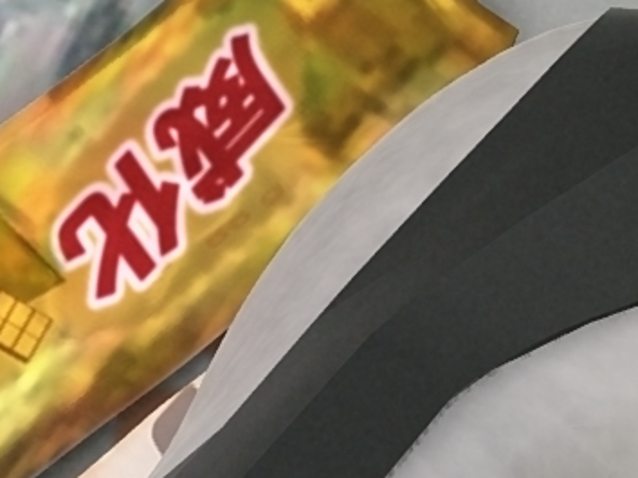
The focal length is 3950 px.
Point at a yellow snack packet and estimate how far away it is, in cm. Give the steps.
Pixel: (8, 240)
Edges: (10, 119), (196, 355)
Apparent size = √((196 - 10)² + (355 - 119)²) = 300 px
Physical size ≈ 6.6 cm
Depth = focal length × physical size / apparent size = 3950 × 6.6 / 300 = 86.9 cm
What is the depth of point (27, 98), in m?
0.89
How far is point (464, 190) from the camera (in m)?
0.41
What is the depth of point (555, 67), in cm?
42.8
